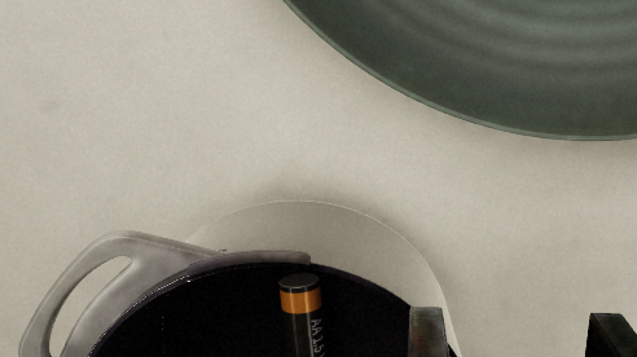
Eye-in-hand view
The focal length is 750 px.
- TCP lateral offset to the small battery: left 2.2 inches
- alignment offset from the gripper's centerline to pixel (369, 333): left 1.4 inches and down 1.7 inches
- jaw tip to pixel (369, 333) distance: 4.6 inches
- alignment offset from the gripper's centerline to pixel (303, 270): left 2.3 inches and down 0.7 inches
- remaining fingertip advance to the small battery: 3.4 inches
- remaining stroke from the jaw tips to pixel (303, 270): 4.0 inches
